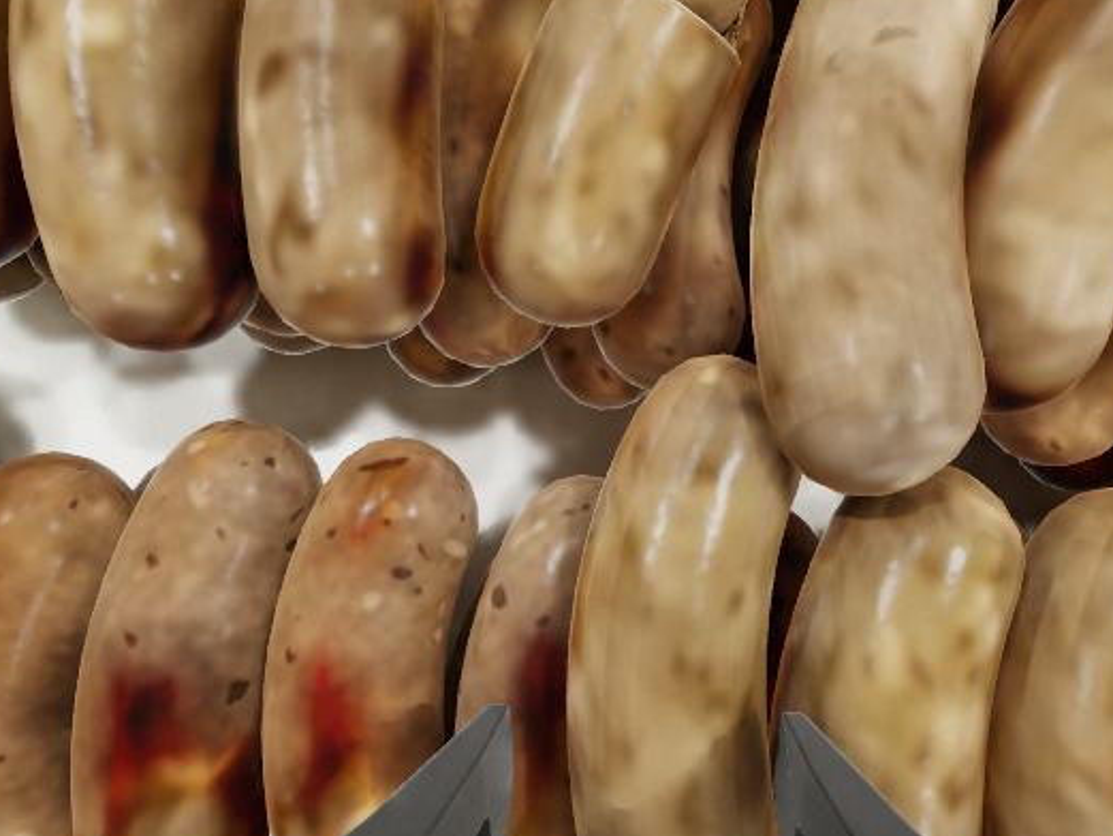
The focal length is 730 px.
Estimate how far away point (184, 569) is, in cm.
13.5
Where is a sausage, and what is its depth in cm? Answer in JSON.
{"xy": [701, 567], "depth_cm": 10.9}
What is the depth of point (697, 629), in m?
0.108
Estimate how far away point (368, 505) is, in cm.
13.3
